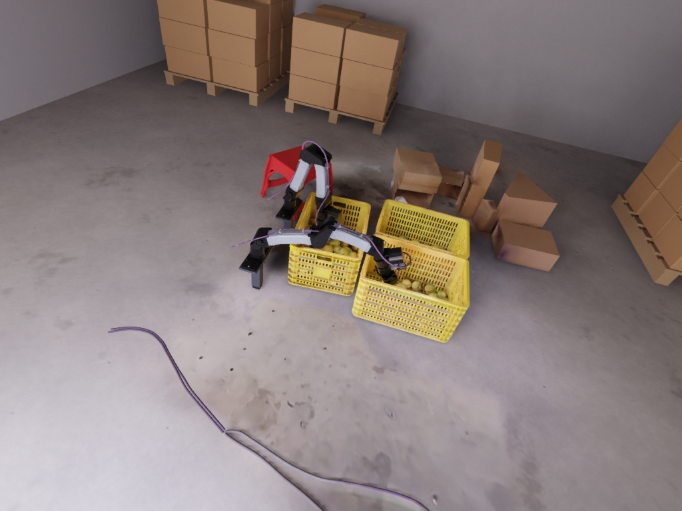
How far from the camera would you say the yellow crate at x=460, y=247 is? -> 2.06 m
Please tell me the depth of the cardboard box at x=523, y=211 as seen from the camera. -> 2.39 m
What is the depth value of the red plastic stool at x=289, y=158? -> 2.26 m
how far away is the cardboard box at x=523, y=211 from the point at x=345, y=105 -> 1.86 m
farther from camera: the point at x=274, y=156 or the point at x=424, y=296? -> The point at x=274, y=156
